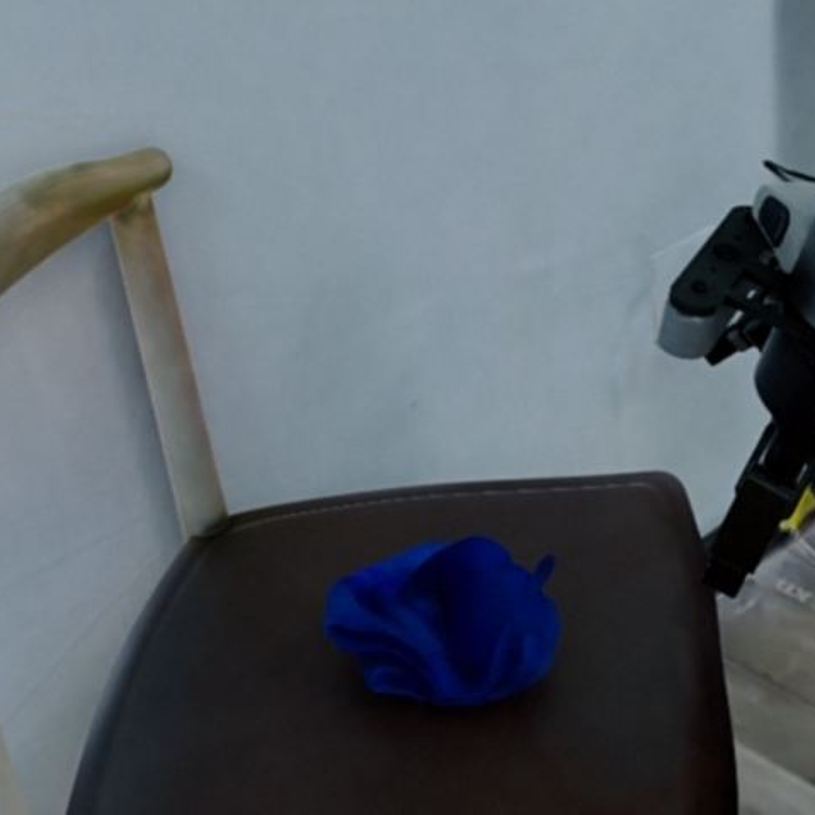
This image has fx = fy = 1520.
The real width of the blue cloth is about 0.13 m.
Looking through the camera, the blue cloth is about 0.85 m away.
